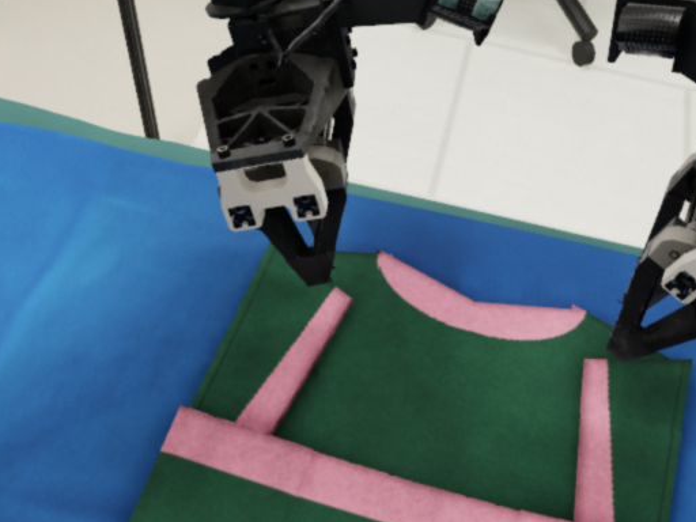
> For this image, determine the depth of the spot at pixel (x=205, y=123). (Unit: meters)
It's 0.371 m away.
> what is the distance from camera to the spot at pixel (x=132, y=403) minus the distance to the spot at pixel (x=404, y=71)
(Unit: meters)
Estimated -1.293 m.
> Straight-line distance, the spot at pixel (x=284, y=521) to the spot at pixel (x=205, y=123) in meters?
Roughly 0.206 m.
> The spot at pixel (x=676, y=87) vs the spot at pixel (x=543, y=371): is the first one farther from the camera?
yes
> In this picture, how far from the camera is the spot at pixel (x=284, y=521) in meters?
Its depth is about 0.413 m.
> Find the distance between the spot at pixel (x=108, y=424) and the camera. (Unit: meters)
Somewhere near 0.451 m.
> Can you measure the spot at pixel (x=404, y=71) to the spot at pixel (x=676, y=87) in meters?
0.617 m
